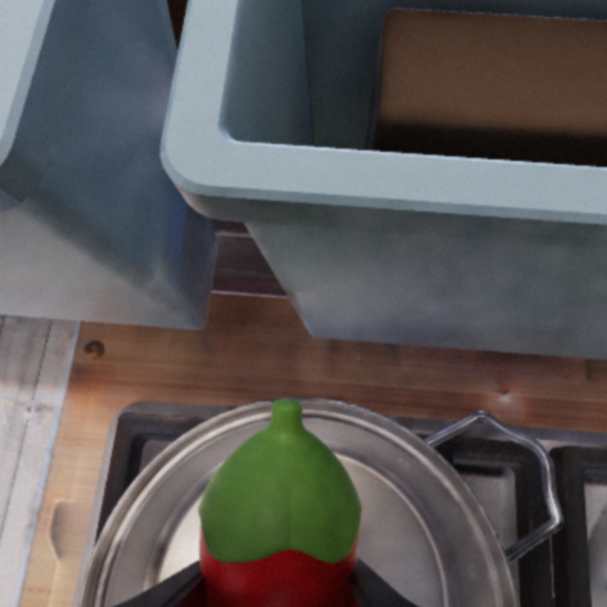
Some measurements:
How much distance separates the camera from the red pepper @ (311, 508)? about 8.2 centimeters
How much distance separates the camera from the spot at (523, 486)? about 17.2 centimeters
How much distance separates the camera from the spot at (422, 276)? about 7.3 centimeters
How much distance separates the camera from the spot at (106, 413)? about 20.2 centimeters
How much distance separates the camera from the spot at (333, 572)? about 8.4 centimeters
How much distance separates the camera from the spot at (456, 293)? about 8.2 centimeters
